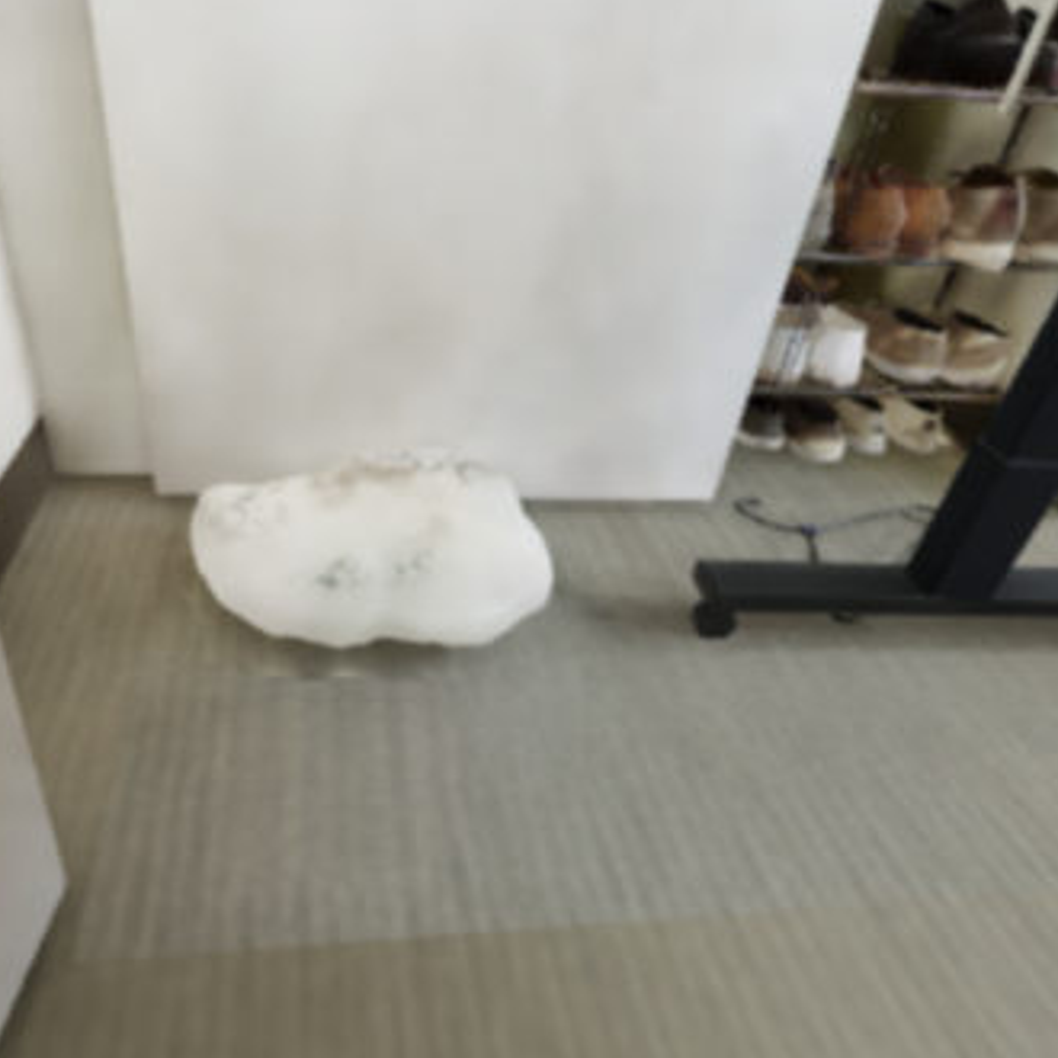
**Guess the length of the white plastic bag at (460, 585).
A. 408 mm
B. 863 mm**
A.

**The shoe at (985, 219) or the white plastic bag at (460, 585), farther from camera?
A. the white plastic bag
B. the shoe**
B.

